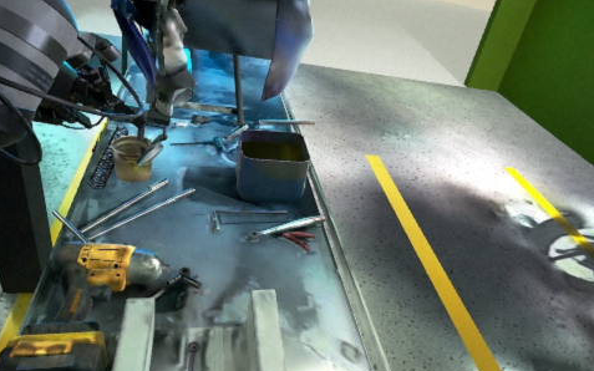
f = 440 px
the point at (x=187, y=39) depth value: 106.4 cm
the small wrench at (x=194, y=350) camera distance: 70.7 cm
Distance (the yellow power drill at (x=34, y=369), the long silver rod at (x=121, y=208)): 42.6 cm
